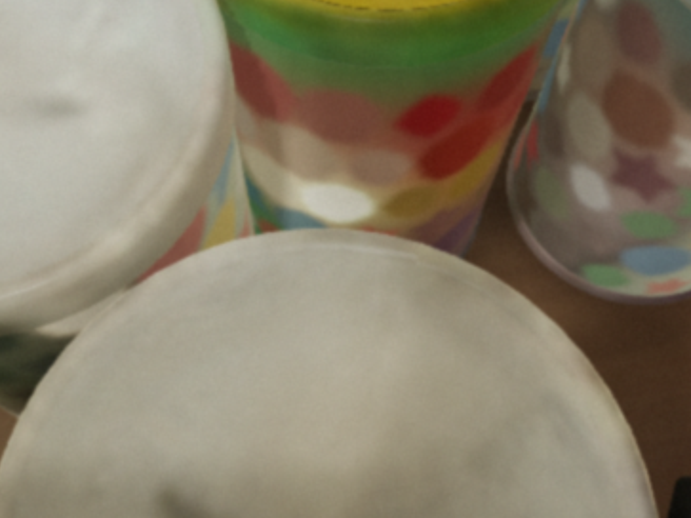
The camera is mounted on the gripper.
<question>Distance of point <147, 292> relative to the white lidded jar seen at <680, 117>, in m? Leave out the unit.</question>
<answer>0.096</answer>
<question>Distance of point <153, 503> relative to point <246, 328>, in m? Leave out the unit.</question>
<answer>0.019</answer>
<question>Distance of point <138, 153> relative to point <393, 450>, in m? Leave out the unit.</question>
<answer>0.045</answer>
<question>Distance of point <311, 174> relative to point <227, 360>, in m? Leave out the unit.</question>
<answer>0.065</answer>
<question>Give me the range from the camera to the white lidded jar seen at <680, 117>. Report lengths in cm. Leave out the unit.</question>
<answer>13.2</answer>
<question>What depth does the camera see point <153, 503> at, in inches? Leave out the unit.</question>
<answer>2.7</answer>
